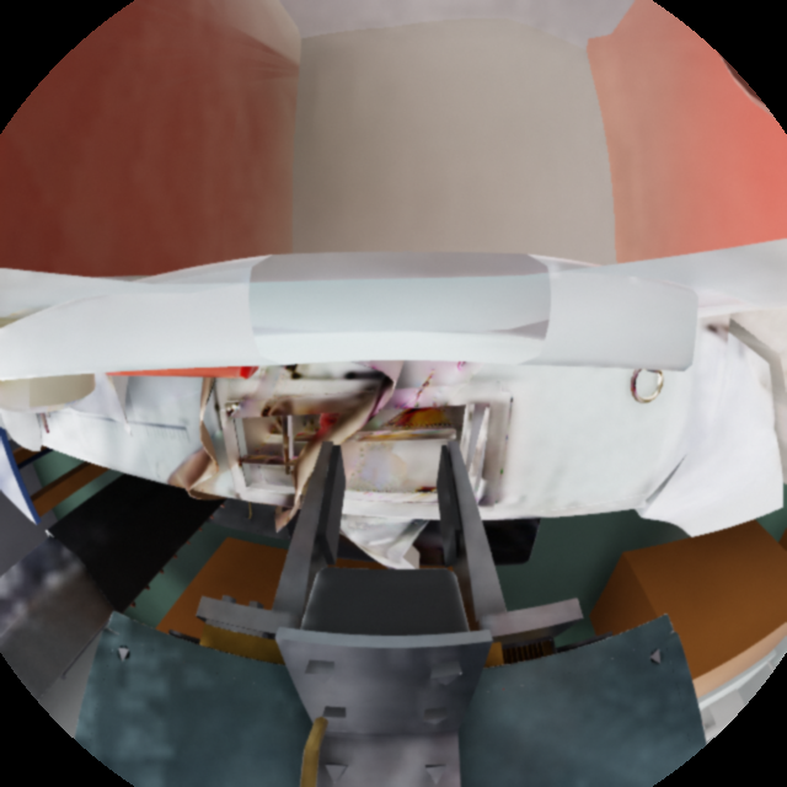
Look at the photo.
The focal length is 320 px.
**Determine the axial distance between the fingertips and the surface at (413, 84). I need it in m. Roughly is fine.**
Still 0.05 meters.

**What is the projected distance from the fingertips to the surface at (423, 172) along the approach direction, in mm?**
38 millimeters more.

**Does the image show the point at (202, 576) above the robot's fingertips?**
No.

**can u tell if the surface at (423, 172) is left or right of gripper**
The answer is right.

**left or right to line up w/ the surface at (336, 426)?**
The answer is left.

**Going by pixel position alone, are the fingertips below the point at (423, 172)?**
Yes.

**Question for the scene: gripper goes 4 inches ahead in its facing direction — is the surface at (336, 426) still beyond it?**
No.

